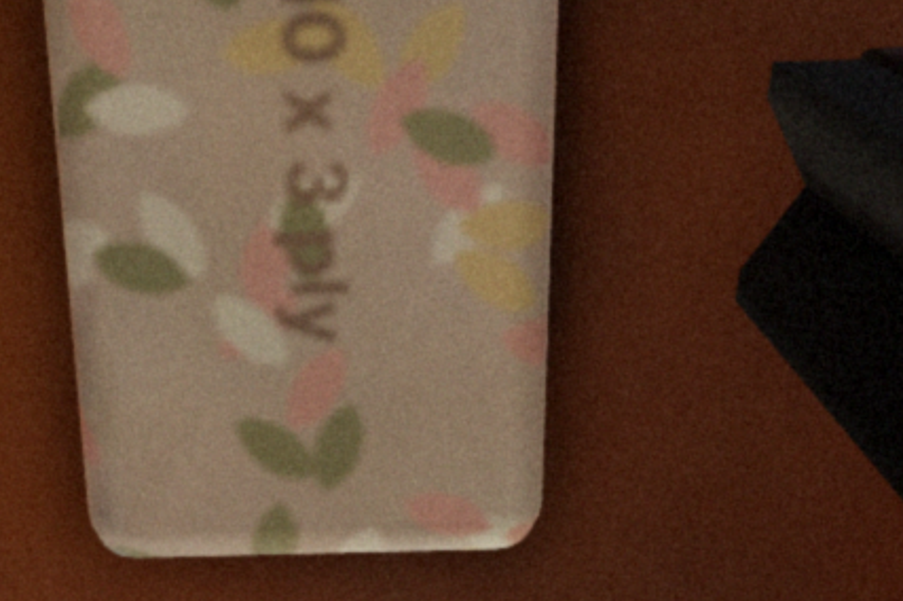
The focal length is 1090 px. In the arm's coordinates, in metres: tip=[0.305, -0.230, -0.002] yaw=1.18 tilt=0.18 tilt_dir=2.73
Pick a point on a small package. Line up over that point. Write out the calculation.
Small package: pixel (263, 326)
Where the gripper would land: (296, 126)
Gap right in the picture ≈ -0.004 m
Gap up in the picture ≈ -0.024 m
Picture right, in the arm's axes = (cos(yaw), sin(yaw)) = (cos(1.18), sin(1.18)) = (0.381, 0.925)
Picture up, in the arm's axes = (-sin(yaw), cos(yaw)) = (-0.925, 0.381)
Move = gap right * picture right + gap up * picture up = -0.004 * (0.381, 0.925) + (-0.024) * (-0.925, 0.381) = (0.021, -0.013) m
Target = tip + move = (0.305, -0.230) + (0.021, -0.013) = (0.326, -0.243) m
Length of the move = sqrt(0.021^2 + (-0.013)^2) = 0.025 m
Already lined up (within 0.02 m)? 0.025 >= 0.02, so no
